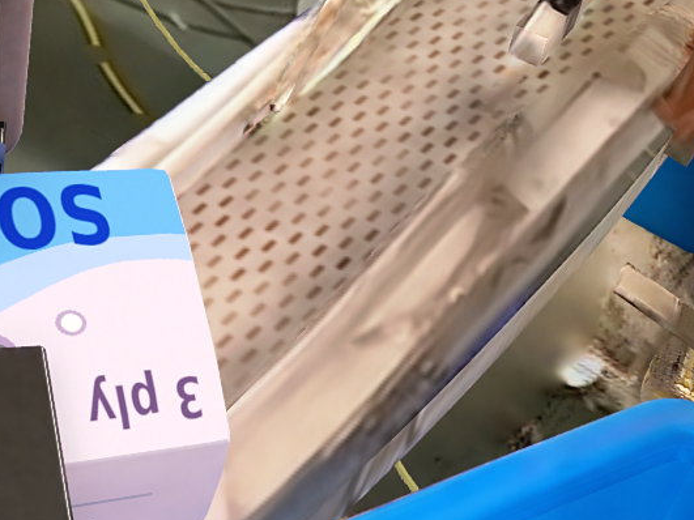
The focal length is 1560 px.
(1) distance from camera to the spot at (136, 319)?
Solution: Somewhere near 38.7 cm.
(2) depth from camera for the spot at (169, 251)
Solution: Estimated at 40.3 cm.
(3) Give me the depth of the spot at (59, 101).
Solution: 209.5 cm from the camera.
(4) whether the spot at (482, 467) is farther from the viewer than the spot at (170, 8)
(yes/no)
Solution: no
(5) Distance of the spot at (260, 165) from the lens?
Solution: I'd say 78.2 cm.
